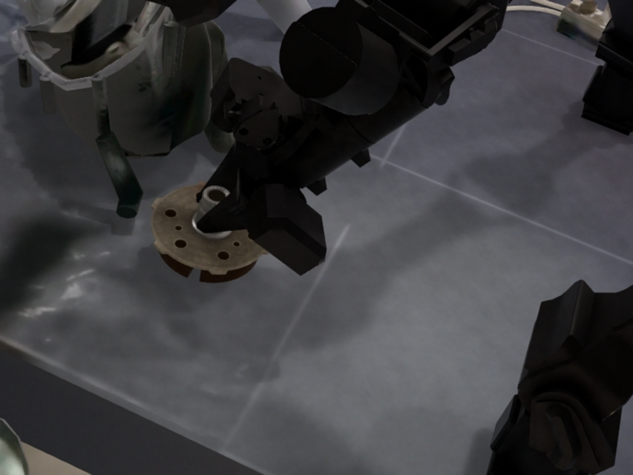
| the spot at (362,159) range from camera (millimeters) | 608 |
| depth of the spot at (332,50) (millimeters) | 501 |
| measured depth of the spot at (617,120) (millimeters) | 1017 |
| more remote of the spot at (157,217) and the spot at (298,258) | spot at (157,217) |
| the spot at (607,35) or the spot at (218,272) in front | spot at (218,272) |
